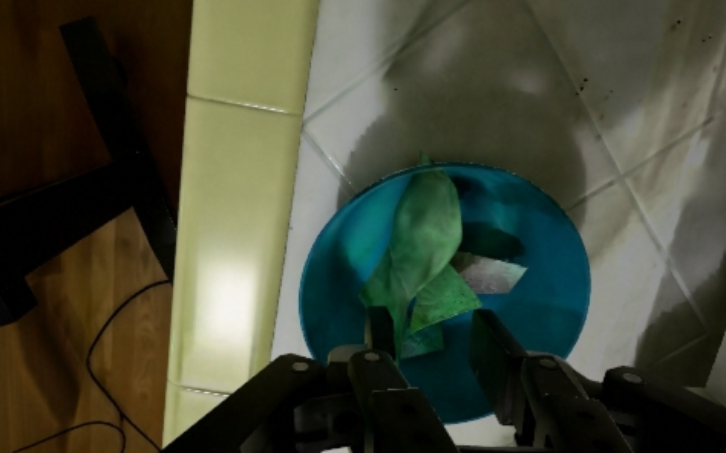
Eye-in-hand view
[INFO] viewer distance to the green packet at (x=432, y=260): 20.7 cm
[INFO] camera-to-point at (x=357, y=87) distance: 21.3 cm
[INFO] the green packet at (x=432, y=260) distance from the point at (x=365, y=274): 4.5 cm
